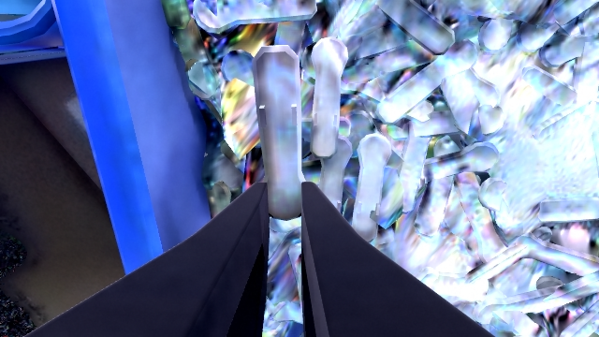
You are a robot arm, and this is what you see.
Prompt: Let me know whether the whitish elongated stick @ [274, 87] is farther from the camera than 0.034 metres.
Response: Yes

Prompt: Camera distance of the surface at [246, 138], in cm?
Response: Approximately 12.1 centimetres

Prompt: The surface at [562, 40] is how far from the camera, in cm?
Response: Approximately 13.2 centimetres

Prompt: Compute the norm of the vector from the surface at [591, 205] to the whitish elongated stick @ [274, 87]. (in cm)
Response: Approximately 13.5 centimetres

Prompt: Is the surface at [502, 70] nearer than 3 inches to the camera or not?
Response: No

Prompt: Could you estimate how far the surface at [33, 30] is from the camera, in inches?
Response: Approximately 3.9 inches

